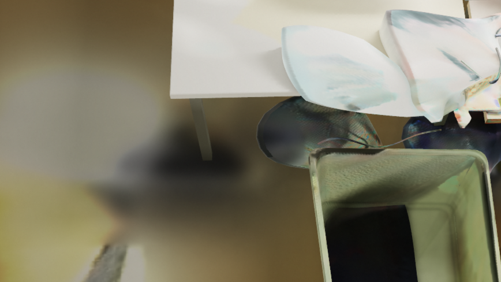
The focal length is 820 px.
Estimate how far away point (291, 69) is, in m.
3.291
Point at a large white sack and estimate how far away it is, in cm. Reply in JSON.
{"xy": [468, 52], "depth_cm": 309.9}
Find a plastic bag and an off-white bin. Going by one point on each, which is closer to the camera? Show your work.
Plastic bag: pixel (308, 64), depth ~ 327.3 cm
Off-white bin: pixel (439, 239), depth ~ 380.7 cm
Compare the depths: 327.3 < 380.7
Closer to the camera: plastic bag
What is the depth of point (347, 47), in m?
3.243
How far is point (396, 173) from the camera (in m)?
3.593
